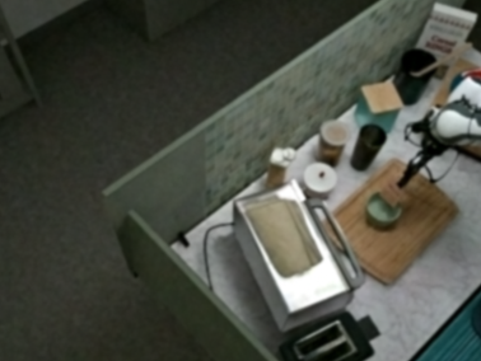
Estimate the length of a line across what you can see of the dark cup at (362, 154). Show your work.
Physical size ≈ 16.9 cm
Edge pixels: (355, 170), (377, 126)
Size in pixels = sqrt((377 - 355)^2 + (170 - 126)^2) = 49 px
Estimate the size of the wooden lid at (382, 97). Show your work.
Physical size ≈ 12.2 cm
Edge pixels: (365, 101), (398, 94)
Size in pixels = sqrt((398 - 365)^2 + (101 - 94)^2) = 34 px
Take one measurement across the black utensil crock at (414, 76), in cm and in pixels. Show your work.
Physical size ≈ 12.8 cm
Edge pixels: (397, 67), (428, 85)
Size in pixels = sqrt((428 - 397)^2 + (85 - 67)^2) = 36 px
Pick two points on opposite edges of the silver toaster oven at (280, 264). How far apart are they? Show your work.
Physical size ≈ 40.4 cm
Edge pixels: (252, 193), (303, 322)
Size in pixels = sqrt((303 - 252)^2 + (322 - 193)^2) = 139 px
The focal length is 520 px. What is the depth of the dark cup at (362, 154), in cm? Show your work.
Depth = focal length * physical size / size in pixels = 520 * 16.9 / 49 = 179.3 cm
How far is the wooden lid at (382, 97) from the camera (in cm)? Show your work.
Depth = focal length * physical size / size in pixels = 520 * 12.2 / 34 = 186.6 cm
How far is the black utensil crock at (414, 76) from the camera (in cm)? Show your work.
Depth = focal length * physical size / size in pixels = 520 * 12.8 / 36 = 184.9 cm
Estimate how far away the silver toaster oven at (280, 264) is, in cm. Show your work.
Depth = focal length * physical size / size in pixels = 520 * 40.4 / 139 = 151.1 cm
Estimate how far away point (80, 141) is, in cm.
284.8
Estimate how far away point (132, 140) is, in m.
2.869
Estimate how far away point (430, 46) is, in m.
1.906
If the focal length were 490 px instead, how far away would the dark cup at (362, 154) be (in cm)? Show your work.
Depth = focal length * physical size / size in pixels = 490 * 16.9 / 49 = 169.0 cm
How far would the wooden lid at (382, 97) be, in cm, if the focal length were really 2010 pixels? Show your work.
Depth = focal length * physical size / size in pixels = 2010 * 12.2 / 34 = 721.2 cm
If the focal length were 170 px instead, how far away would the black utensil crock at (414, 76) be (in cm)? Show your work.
Depth = focal length * physical size / size in pixels = 170 * 12.8 / 36 = 60.4 cm
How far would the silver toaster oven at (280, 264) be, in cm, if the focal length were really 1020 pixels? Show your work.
Depth = focal length * physical size / size in pixels = 1020 * 40.4 / 139 = 296.5 cm
